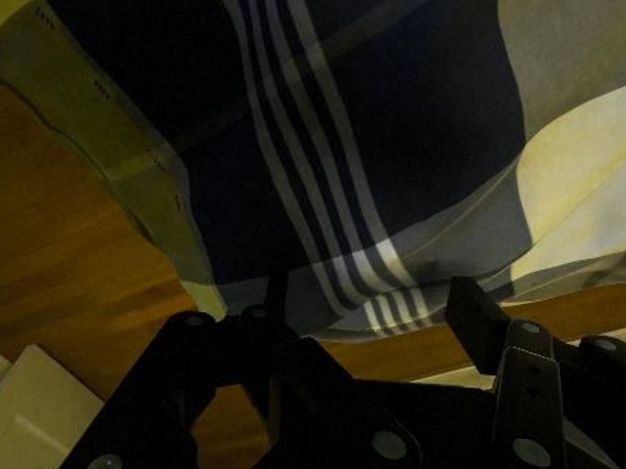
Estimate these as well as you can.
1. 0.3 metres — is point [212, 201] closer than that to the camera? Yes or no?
Yes
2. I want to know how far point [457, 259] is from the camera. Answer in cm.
18.5
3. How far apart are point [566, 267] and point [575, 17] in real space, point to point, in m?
0.164
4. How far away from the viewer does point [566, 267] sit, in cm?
24.5
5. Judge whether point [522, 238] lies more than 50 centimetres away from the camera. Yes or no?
No
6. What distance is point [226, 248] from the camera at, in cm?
18.7
